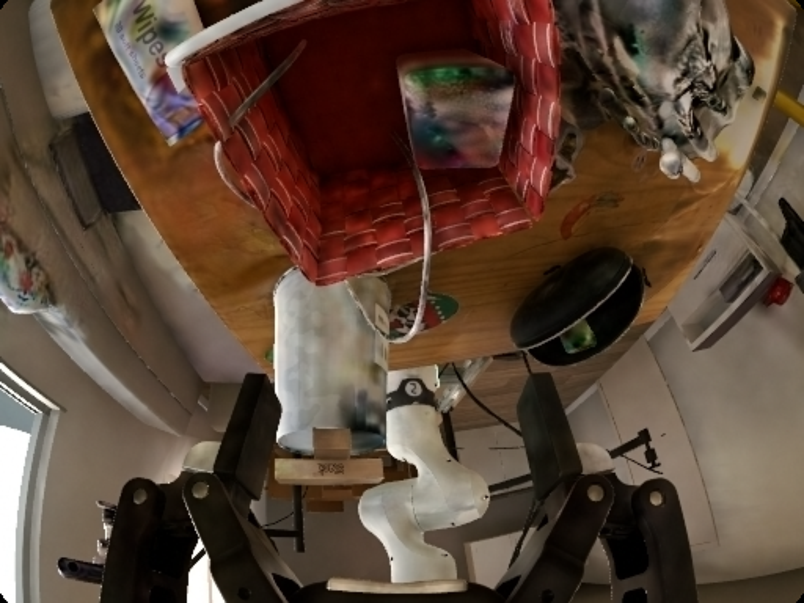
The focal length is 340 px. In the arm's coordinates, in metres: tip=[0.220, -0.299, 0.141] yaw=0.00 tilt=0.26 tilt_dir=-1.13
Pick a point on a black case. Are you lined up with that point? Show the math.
Black case: pixel (591, 275)
Going straight down, the gripper lands at: (374, 159)
Error right in the picture ≈ 0.191 m
Error up in the picture ≈ -0.099 m
Picture right, in the arm's axes = (cos(yaw), sin(yaw)) = (cos(0.00), sin(0.00)) = (1.000, 0.000)
Picture up, in the arm's axes = (-sin(yaw), cos(yaw)) = (0.000, 1.000)
Move = error right * picture right + error up * picture up = 0.191 * (1.000, 0.000) + (-0.099) * (0.000, 1.000) = (0.191, -0.099) m
Target = tip + move = (0.220, -0.299) + (0.191, -0.099) = (0.411, -0.398) m
Distance to move = sqrt(0.191^2 + (-0.099)^2) = 0.215 m
Lined up (within 0.02 m)? 0.215 >= 0.02, so no
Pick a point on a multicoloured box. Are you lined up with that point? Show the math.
Multicoloured box: pixel (448, 107)
Going straight down, the gripper lands at: (374, 159)
Error right in the picture ≈ 0.031 m
Error up in the picture ≈ 0.058 m
Picture right, in the arm's axes = (cos(yaw), sin(yaw)) = (cos(0.00), sin(0.00)) = (1.000, 0.000)
Picture up, in the arm's axes = (-sin(yaw), cos(yaw)) = (0.000, 1.000)
Move = error right * picture right + error up * picture up = 0.031 * (1.000, 0.000) + 0.058 * (0.000, 1.000) = (0.031, 0.058) m
Target = tip + move = (0.220, -0.299) + (0.031, 0.058) = (0.251, -0.241) m
Distance to move = sqrt(0.031^2 + 0.058^2) = 0.066 m
Lined up (within 0.02 m)? 0.066 >= 0.02, so no
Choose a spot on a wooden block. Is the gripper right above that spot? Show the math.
Wooden block: pixel (317, 470)
Going straight down, the gripper lands at: (374, 159)
Error right in the picture ≈ -0.058 m
Error up in the picture ≈ -0.128 m
Picture right, in the arm's axes = (cos(yaw), sin(yaw)) = (cos(0.00), sin(0.00)) = (1.000, 0.000)
Picture up, in the arm's axes = (-sin(yaw), cos(yaw)) = (0.000, 1.000)
Move = error right * picture right + error up * picture up = -0.058 * (1.000, 0.000) + (-0.128) * (0.000, 1.000) = (-0.058, -0.128) m
Target = tip + move = (0.220, -0.299) + (-0.058, -0.128) = (0.162, -0.427) m
Distance to move = sqrt((-0.058)^2 + (-0.128)^2) = 0.141 m
Lined up (within 0.02 m)? 0.141 >= 0.02, so no
